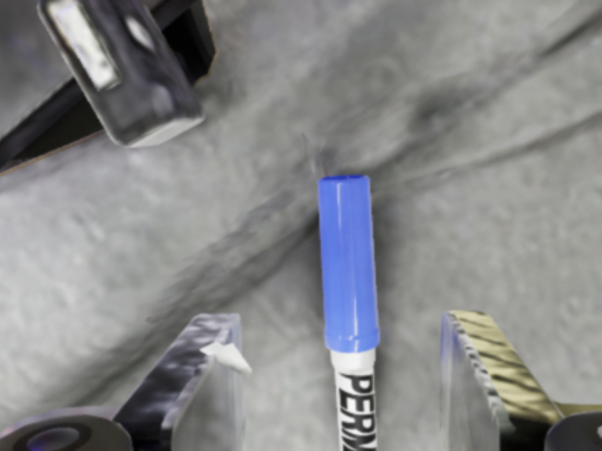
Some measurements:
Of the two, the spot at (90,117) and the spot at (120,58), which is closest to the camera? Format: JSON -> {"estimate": "spot at (120,58)"}
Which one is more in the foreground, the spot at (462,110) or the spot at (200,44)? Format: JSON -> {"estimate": "spot at (462,110)"}
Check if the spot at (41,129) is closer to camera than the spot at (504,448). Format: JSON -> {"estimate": false}
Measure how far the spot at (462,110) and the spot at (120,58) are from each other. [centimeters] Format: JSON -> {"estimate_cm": 9.2}
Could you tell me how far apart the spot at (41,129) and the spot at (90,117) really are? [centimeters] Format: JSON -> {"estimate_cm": 25.2}
